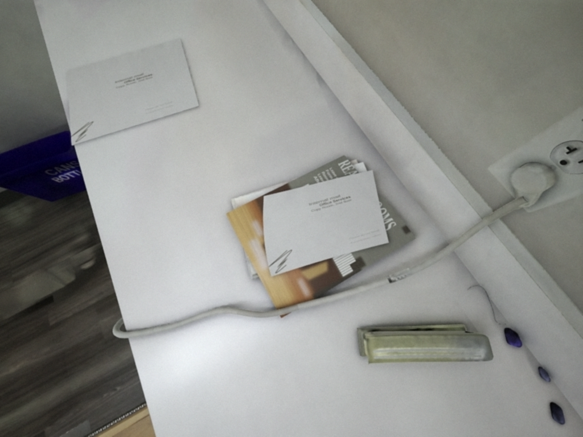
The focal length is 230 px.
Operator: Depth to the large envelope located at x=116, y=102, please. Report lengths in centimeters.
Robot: 54.6
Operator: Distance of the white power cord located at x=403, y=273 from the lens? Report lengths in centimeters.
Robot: 33.4
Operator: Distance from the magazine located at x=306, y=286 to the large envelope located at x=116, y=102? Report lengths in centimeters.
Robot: 61.7
